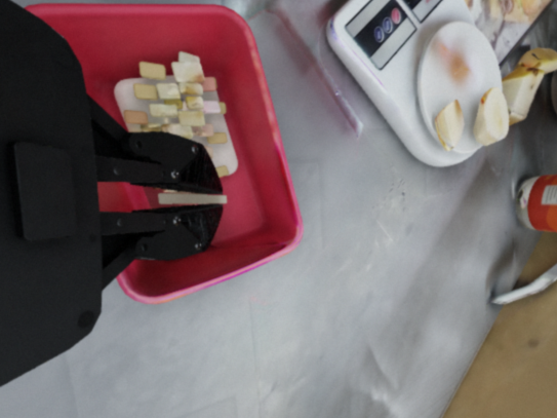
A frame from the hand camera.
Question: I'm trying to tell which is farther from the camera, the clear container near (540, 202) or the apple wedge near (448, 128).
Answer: The clear container

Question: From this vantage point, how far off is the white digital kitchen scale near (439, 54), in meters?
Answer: 0.278 meters

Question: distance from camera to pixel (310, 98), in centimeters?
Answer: 27.9 centimeters

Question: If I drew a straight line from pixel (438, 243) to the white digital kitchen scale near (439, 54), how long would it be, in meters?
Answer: 0.239 meters

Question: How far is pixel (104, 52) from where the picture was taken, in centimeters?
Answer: 20.4 centimeters

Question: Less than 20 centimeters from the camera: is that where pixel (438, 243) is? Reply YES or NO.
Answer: NO

